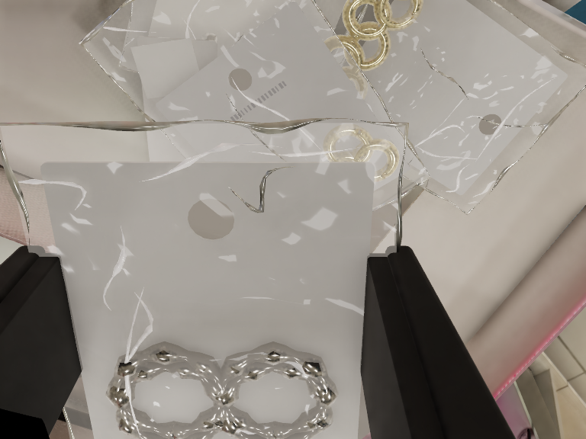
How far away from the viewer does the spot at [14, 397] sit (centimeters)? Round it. 7 centimeters
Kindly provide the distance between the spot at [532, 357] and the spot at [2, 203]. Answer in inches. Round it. 7 inches
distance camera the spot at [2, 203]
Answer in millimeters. 181 millimeters
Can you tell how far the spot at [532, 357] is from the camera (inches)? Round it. 7 inches
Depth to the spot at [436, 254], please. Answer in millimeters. 205 millimeters
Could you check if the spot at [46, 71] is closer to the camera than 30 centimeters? Yep
